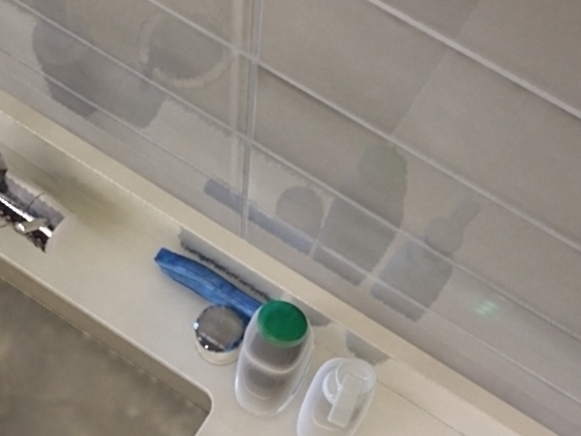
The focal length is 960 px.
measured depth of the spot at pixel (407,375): 78 cm
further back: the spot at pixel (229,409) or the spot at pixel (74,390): the spot at pixel (74,390)
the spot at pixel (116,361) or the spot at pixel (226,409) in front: the spot at pixel (226,409)
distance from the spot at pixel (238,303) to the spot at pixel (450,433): 22 cm
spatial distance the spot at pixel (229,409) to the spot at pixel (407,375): 16 cm
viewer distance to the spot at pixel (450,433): 84 cm
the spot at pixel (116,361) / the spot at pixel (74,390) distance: 5 cm
